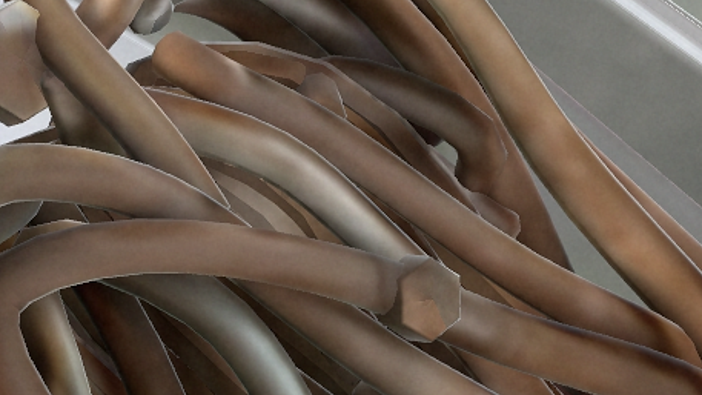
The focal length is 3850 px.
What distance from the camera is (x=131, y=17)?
523mm

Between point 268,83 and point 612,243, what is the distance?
0.051 meters

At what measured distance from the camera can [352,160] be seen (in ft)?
1.709

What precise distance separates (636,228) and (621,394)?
2.5 centimetres

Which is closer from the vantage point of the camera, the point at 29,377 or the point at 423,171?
the point at 29,377

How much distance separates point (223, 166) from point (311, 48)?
0.033 meters

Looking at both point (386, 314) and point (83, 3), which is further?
point (83, 3)

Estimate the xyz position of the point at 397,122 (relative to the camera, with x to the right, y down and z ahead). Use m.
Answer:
(0.006, -0.010, 0.536)

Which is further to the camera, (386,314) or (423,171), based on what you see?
(423,171)

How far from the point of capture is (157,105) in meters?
0.504

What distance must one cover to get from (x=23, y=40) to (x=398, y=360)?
6.7 centimetres

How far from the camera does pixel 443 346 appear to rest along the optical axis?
1.758ft

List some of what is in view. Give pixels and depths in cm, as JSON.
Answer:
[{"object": "bent rusty bolt", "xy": [664, 266], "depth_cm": 52.0}]

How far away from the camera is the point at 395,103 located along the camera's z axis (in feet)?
1.761

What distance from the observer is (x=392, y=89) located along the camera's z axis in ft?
1.761

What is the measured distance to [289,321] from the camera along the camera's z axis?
0.494 metres

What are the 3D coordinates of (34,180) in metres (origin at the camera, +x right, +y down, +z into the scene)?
(-0.040, -0.002, 0.483)

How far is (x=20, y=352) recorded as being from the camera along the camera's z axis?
0.484 metres
